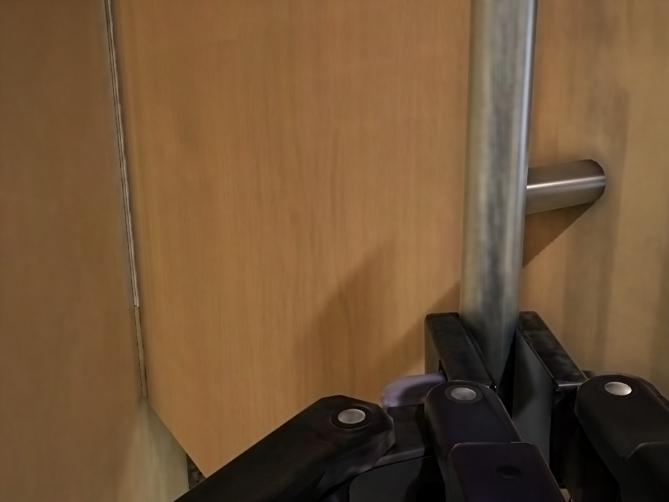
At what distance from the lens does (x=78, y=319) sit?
13.42 inches

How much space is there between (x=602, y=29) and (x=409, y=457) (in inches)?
3.73

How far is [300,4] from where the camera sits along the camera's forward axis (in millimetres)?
257

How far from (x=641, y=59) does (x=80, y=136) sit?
283 millimetres

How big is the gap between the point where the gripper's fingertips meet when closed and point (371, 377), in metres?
0.093

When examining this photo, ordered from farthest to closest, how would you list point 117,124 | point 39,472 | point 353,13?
point 117,124 → point 39,472 → point 353,13

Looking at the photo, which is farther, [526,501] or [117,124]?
[117,124]

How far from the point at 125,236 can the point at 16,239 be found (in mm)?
239

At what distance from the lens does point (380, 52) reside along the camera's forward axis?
0.727ft

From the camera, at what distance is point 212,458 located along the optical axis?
0.421 m

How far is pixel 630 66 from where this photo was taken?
0.150 m

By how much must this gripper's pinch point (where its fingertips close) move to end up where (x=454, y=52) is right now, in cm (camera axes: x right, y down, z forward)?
(-0.1, -7.2, 2.6)

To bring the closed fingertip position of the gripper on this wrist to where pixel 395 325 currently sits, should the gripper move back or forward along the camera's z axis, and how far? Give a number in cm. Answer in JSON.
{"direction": "forward", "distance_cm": 7.0}

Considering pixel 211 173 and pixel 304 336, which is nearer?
pixel 304 336

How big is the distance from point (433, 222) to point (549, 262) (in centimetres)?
4.3

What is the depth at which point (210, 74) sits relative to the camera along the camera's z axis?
33.5 centimetres

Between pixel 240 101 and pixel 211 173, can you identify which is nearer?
pixel 240 101

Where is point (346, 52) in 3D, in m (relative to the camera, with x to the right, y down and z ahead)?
(0.004, -0.061, 0.237)

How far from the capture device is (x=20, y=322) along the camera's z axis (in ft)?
0.832

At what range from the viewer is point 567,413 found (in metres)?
0.130

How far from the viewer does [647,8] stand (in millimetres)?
144

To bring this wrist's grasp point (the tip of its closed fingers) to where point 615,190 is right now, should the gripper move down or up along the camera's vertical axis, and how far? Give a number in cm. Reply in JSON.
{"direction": "up", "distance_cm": 3.5}

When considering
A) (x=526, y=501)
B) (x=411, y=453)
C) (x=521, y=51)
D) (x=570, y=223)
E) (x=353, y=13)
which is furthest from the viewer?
(x=353, y=13)

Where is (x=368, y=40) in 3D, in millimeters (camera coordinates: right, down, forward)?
(10, -62, 226)

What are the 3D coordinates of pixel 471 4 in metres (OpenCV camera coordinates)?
(0.025, -0.045, 0.140)

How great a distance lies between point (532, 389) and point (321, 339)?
14.7 centimetres

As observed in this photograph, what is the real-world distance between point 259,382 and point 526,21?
0.240 meters
